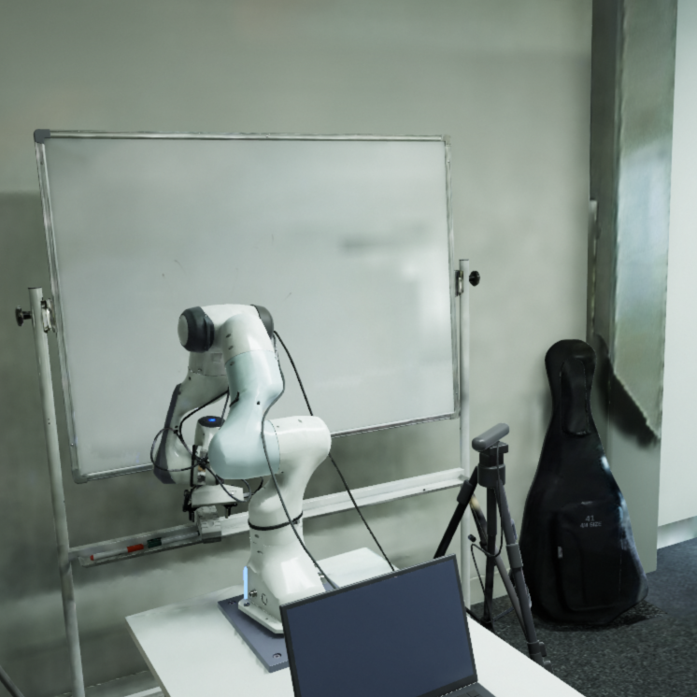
- From this vantage point, how far off is the spot at [120, 84]? Report lengths in feet. Just the number.
= 7.6
- Length of the straight line joining the guitar bag at [584, 561] and the whiteboard at [313, 207]? Report lengths in feet. Just the number.
= 5.4
- Compared to the spot at [199, 416], how much farther from the lens is the guitar bag at [584, 561]? Report lengths in feet. Just the number.
= 2.2
- What's the camera depth reading for the whiteboard at [313, 207]? Report lengths in feet. Just the number.
= 7.5
